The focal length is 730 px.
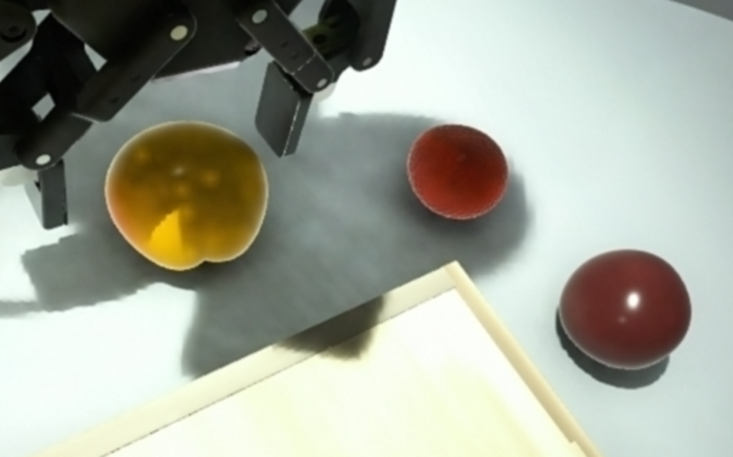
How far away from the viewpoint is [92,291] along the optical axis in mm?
278

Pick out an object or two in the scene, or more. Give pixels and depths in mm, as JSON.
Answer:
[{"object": "dark red plum", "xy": [611, 292], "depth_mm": 289}, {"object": "small red fruit", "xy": [456, 169], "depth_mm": 315}, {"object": "orange fruit", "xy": [155, 188], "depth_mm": 257}]

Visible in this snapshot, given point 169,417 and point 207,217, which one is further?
point 207,217

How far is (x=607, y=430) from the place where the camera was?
0.984 ft

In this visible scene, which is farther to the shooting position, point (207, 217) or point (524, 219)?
point (524, 219)

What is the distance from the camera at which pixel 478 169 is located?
31.6 centimetres

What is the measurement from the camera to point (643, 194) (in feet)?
1.288

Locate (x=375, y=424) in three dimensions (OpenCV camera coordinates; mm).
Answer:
(3, 59, 219)

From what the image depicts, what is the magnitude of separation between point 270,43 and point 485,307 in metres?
0.115

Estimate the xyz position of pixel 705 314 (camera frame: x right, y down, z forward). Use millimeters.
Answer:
(165, 42, 352)

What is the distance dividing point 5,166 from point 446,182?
0.570 feet

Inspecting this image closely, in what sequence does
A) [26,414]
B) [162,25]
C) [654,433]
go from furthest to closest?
[654,433], [26,414], [162,25]

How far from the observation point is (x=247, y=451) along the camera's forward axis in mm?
205

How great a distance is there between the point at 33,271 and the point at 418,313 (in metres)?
0.146

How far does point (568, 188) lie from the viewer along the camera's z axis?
38.0 centimetres

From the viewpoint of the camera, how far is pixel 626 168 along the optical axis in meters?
0.402

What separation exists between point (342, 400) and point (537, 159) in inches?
8.36

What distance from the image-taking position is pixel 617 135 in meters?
0.417
